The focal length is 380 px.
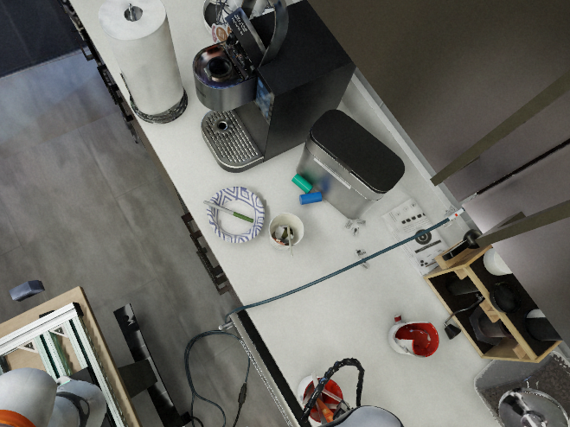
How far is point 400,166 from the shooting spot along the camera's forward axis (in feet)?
3.000

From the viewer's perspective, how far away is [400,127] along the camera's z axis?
1.063m

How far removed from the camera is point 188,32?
1.216 meters

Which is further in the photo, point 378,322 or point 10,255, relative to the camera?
point 10,255

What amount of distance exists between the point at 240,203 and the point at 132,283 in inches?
39.38

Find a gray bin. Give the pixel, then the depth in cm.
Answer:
(336,164), 91.2 cm

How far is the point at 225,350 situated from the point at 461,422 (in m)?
1.069

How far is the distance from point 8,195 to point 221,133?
140.2 centimetres

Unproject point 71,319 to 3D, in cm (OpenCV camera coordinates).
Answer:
(-56.8, 28.2, 99.3)

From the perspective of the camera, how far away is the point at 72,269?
176.0 centimetres

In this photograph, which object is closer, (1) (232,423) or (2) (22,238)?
(1) (232,423)

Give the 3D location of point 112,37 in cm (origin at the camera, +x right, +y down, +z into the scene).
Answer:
(-37.0, -37.7, 79.6)

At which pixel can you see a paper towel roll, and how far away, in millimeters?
[150, 40], 821 millimeters

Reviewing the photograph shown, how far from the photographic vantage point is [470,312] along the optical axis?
1042 mm

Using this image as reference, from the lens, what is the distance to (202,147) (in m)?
1.099

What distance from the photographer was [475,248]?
0.941 metres

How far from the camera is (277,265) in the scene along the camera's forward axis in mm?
1021

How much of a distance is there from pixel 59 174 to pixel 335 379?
169.6 centimetres

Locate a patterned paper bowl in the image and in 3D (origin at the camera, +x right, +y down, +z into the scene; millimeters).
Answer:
[233, 200], at (-146, -38, 1057)

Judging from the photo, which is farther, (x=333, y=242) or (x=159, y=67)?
(x=333, y=242)
